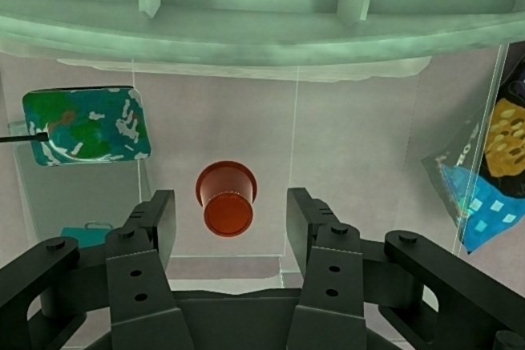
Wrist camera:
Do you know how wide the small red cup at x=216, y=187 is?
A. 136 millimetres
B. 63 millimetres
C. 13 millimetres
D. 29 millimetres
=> D
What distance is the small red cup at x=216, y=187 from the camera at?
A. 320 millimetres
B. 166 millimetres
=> B
